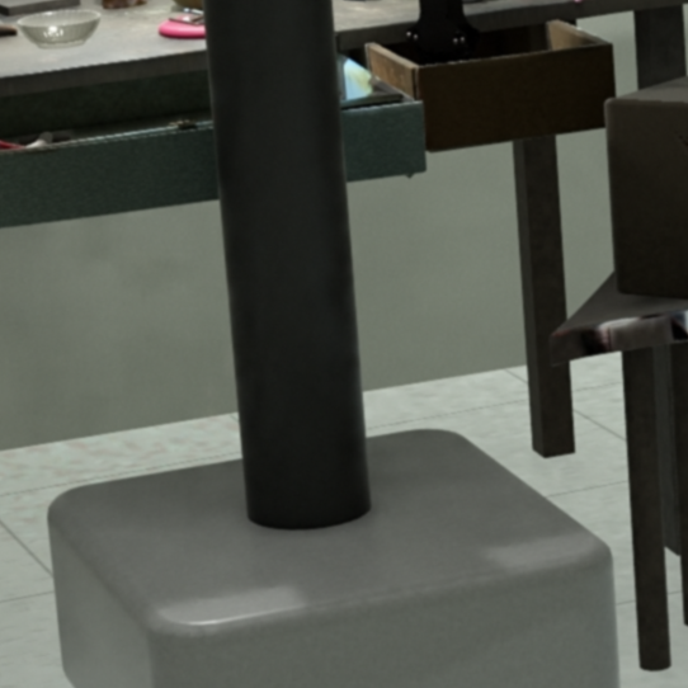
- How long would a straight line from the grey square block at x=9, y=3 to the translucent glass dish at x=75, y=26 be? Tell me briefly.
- Best guess: 0.29 meters.
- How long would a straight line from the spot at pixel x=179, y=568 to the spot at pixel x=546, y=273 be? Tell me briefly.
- Best guess: 1.18 meters.
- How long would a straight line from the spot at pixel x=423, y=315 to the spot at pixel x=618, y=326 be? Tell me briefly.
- Best guess: 1.29 meters.
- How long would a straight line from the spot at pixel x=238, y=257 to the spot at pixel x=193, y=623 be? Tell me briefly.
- Best guess: 0.40 meters.
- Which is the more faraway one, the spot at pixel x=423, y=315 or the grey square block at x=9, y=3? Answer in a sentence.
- I think the spot at pixel x=423, y=315.
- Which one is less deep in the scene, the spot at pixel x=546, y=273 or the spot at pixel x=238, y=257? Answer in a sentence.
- That would be the spot at pixel x=238, y=257.
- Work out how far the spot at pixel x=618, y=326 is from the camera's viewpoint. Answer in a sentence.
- I'd say 3.73 meters.
